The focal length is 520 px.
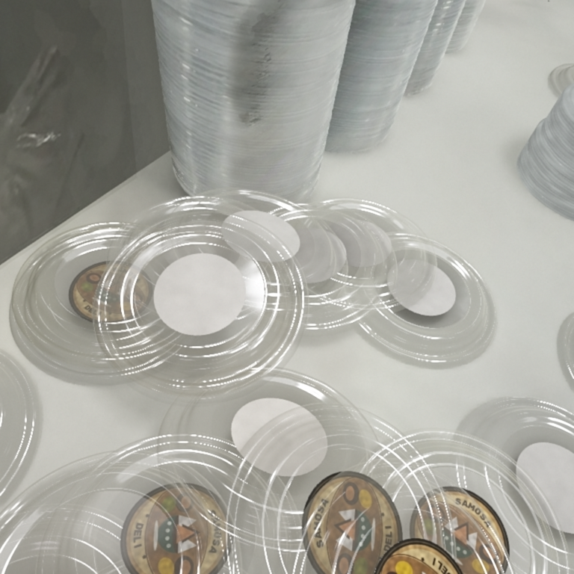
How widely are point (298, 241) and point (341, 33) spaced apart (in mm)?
159

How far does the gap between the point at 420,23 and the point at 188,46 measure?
253 mm

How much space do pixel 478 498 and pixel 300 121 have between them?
30.9 cm

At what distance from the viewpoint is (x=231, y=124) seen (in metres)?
0.412

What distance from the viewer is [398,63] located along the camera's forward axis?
1.727 feet

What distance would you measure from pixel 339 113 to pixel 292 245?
0.211 meters

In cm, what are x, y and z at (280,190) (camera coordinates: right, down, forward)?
(-0.6, -9.0, 48.7)

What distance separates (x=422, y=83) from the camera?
69.5 cm

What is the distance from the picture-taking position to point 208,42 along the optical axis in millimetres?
359

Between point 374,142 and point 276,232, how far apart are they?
0.804 ft

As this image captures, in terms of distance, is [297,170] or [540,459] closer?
[540,459]

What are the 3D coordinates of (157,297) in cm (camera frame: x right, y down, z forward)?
(-9.0, 0.7, 36.5)

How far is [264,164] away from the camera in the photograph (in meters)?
0.450

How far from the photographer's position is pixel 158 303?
1.189ft

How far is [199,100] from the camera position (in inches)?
15.91

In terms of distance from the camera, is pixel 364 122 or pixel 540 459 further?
pixel 364 122

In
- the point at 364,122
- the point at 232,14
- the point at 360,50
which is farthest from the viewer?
the point at 364,122

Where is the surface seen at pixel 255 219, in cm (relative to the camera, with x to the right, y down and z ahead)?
(-2.6, -5.6, 43.3)

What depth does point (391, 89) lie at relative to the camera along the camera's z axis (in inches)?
21.67

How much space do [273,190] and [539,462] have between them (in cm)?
31.2

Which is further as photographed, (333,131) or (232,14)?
(333,131)

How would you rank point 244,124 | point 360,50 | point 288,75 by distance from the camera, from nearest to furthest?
point 288,75
point 244,124
point 360,50

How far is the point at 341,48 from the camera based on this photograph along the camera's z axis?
40.5 centimetres
